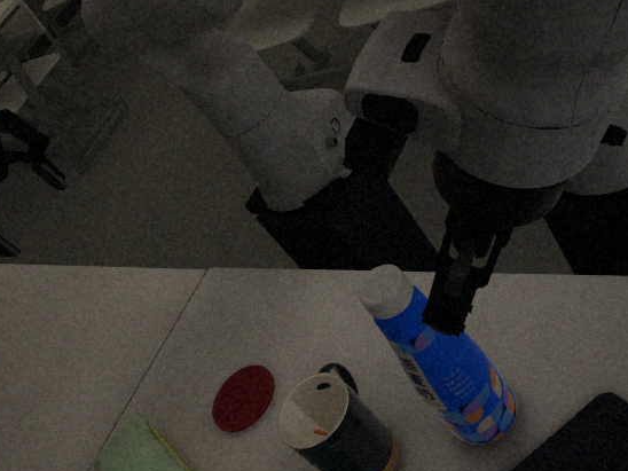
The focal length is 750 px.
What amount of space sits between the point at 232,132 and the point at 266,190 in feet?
0.369

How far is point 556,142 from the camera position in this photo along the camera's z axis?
34.0 centimetres

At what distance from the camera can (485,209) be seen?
401 millimetres

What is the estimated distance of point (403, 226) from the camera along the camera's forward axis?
1.204 m

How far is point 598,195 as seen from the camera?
31.59 inches

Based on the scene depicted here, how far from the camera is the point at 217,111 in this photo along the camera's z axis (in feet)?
3.253

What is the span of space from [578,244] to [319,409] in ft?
1.206

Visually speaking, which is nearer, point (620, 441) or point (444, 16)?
point (444, 16)

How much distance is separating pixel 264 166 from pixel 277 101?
9.4cm

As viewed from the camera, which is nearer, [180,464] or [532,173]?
[532,173]

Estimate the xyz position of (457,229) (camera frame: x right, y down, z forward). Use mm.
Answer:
(83, -3, 428)

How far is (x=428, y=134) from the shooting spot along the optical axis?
14.77 inches

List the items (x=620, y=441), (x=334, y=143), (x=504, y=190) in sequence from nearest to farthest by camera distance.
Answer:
(x=504, y=190) → (x=620, y=441) → (x=334, y=143)

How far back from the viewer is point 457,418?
64.6 centimetres

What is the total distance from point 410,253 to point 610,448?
62.8cm

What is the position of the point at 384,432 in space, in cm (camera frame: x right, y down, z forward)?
(6.7, 18.8, 70.9)

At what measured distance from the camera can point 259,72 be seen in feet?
3.249
